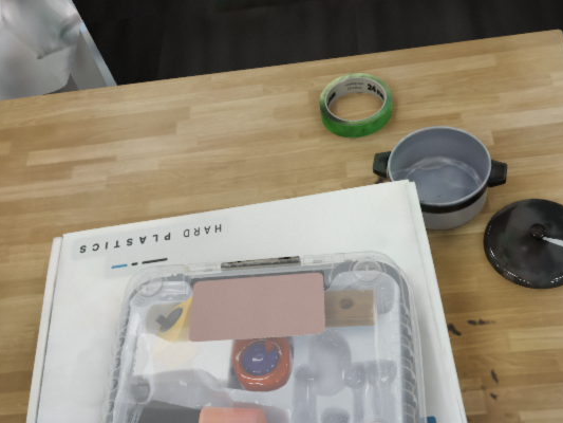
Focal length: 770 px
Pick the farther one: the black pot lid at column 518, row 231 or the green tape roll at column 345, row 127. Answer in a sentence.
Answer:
Of the black pot lid at column 518, row 231 and the green tape roll at column 345, row 127, the more distant from the viewpoint is the green tape roll.
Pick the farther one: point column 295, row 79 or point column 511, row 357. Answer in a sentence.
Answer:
Of point column 295, row 79 and point column 511, row 357, the more distant from the viewpoint is point column 295, row 79.
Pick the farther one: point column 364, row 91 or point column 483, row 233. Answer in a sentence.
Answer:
Of point column 364, row 91 and point column 483, row 233, the more distant from the viewpoint is point column 364, row 91.
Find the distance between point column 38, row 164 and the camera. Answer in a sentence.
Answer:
In camera coordinates, point column 38, row 164 has a depth of 113.3 centimetres.
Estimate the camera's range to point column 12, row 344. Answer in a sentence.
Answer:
The camera sees point column 12, row 344 at a depth of 95.5 centimetres.
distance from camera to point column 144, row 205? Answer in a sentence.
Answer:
Point column 144, row 205 lies at roughly 105.2 centimetres from the camera.
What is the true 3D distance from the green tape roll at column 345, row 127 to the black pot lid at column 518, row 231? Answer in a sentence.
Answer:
As the crow flies, the green tape roll at column 345, row 127 to the black pot lid at column 518, row 231 is 27.4 centimetres.
